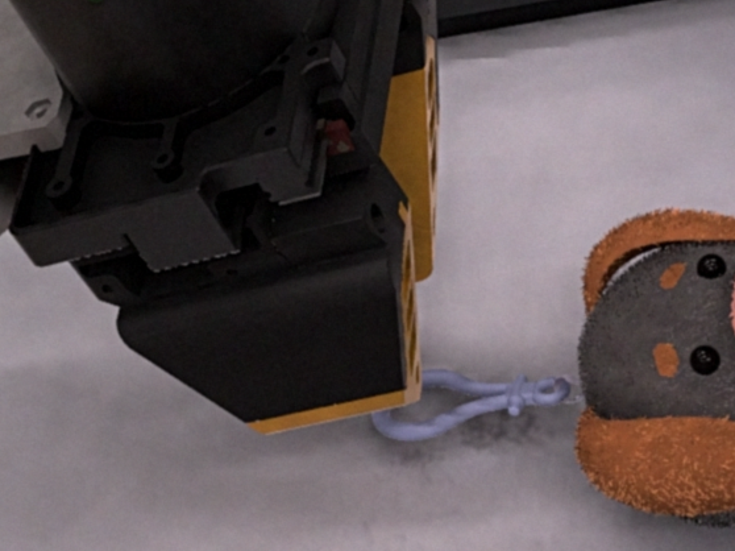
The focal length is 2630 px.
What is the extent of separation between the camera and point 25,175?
51.1 cm

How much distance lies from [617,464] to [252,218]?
0.100 m

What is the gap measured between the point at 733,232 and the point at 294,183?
0.126 metres

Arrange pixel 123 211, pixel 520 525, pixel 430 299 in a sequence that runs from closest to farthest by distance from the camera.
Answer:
1. pixel 123 211
2. pixel 520 525
3. pixel 430 299

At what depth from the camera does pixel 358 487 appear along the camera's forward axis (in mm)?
594

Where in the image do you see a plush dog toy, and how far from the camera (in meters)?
(721, 458), 0.544 meters

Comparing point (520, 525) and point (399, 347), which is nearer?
point (399, 347)

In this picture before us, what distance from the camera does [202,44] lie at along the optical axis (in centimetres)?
49.3

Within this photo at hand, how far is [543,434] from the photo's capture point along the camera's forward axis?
60.3 cm

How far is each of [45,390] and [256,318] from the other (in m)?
0.115

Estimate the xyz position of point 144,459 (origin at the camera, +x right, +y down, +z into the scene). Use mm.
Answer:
(-51, 42, 602)

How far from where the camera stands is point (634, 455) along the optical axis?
0.548 m

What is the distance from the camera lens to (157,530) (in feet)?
1.926

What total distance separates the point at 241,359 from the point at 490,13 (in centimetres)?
20.3

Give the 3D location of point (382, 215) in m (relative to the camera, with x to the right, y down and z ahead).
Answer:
(0.003, -0.012, 0.511)

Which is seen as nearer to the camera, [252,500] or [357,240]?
[357,240]

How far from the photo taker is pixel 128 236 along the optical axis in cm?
49.6

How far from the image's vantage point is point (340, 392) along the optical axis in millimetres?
534
